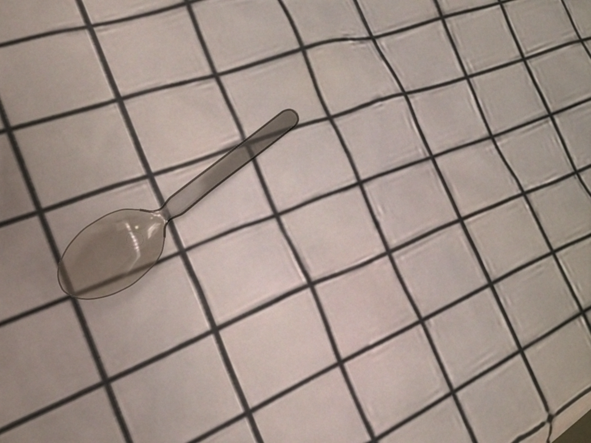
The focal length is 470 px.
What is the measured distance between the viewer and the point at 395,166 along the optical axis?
0.25m

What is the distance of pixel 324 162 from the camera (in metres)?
0.24

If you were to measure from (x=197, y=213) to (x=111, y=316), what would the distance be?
57mm

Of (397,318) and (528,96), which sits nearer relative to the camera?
(397,318)

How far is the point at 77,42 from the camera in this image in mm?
214

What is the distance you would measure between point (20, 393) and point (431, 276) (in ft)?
0.62

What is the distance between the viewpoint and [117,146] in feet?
0.69

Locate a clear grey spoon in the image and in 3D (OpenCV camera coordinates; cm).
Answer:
(140, 237), at (-6.8, 0.7, 20.4)

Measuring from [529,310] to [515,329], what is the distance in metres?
0.01

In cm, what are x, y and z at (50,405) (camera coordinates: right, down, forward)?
(-9.6, 7.2, 18.3)

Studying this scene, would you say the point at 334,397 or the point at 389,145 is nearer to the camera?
the point at 334,397

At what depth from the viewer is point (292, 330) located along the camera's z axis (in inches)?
8.45

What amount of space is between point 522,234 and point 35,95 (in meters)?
0.26

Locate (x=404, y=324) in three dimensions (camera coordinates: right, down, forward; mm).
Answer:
(54, 51, 231)

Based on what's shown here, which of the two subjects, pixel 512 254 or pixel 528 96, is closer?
pixel 512 254

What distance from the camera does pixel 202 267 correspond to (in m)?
0.21

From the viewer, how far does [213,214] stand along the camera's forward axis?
21.5 centimetres

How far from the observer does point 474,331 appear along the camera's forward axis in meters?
0.24
